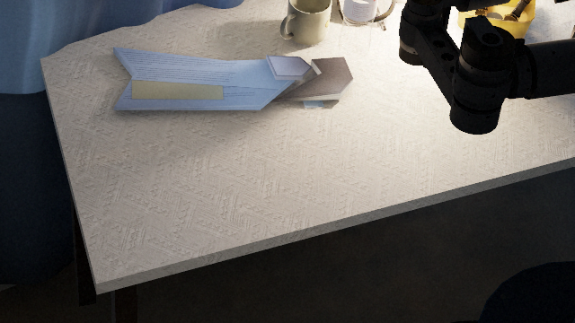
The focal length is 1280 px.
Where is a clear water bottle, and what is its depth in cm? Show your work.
Pixel: (361, 11)
Edges: (342, 26), (370, 30)
Size in the image = sqrt((370 - 342)^2 + (30 - 26)^2) = 28 px
True size: about 5.7 cm
Distance = focal length * true size / size in the image = 1280 * 5.7 / 28 = 260.6 cm
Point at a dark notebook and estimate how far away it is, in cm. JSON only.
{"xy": [330, 73], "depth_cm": 253.8}
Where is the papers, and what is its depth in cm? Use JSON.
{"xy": [146, 85], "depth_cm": 247.4}
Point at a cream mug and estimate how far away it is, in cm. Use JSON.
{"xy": [305, 26], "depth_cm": 257.7}
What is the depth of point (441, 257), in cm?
324.0
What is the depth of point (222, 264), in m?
3.167
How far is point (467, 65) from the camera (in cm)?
208.6
